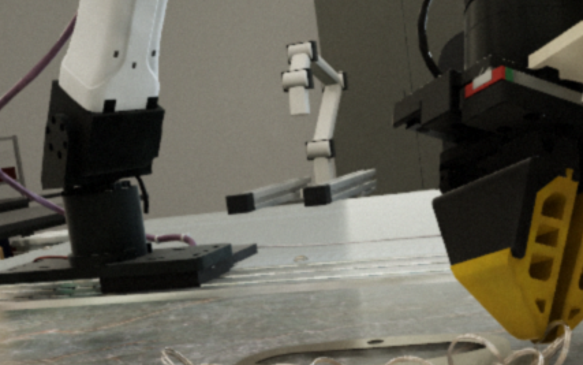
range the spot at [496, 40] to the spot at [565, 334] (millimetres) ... 121
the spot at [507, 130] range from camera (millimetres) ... 309
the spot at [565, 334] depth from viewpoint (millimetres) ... 287
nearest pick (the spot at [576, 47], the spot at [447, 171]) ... spot at [576, 47]
